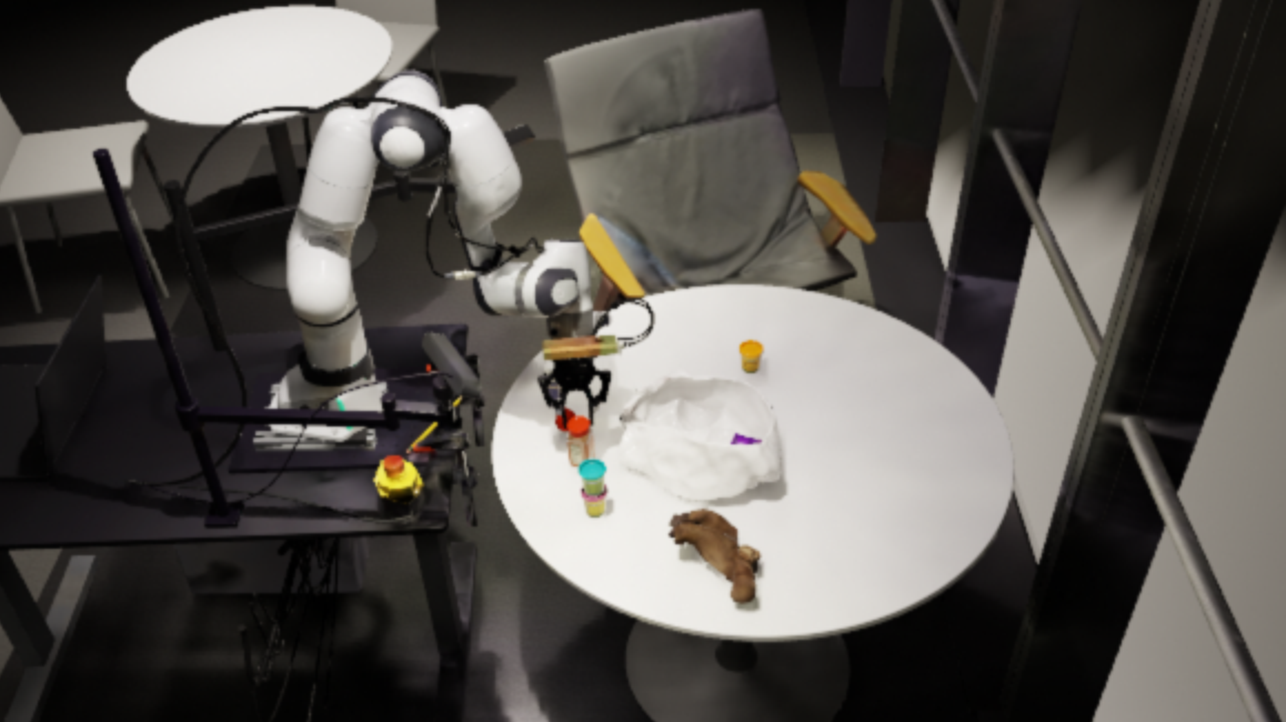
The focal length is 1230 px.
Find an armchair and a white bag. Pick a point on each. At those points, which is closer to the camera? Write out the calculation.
Armchair: at (691, 112), depth ≈ 348.5 cm
White bag: at (680, 454), depth ≈ 229.4 cm
Comparison: 229.4 < 348.5
Closer to the camera: white bag
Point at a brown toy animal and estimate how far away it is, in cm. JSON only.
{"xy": [722, 547], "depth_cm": 213.3}
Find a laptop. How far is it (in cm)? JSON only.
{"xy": [9, 414], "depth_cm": 248.6}
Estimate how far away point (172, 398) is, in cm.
251.6
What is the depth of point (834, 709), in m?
2.769
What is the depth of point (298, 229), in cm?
213.8
